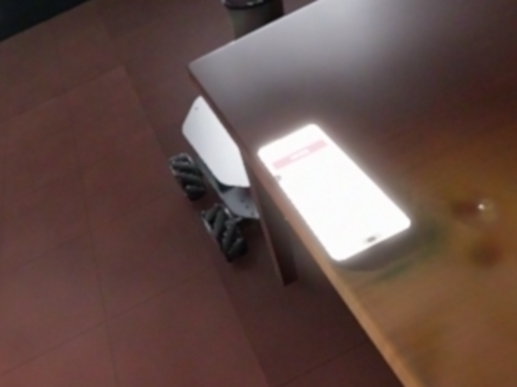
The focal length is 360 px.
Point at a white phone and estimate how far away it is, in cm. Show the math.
Position in the image: (331, 176)
Endpoints: (298, 217), (363, 170)
Size in pixels = √((363 - 298)² + (217 - 170)²) = 80 px
Physical size ≈ 7.8 cm
Distance = focal length × physical size / size in pixels = 360 × 7.8 / 80 = 35.1 cm
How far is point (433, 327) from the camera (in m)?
0.25
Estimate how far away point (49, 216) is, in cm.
157.1
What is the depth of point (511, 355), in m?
0.23
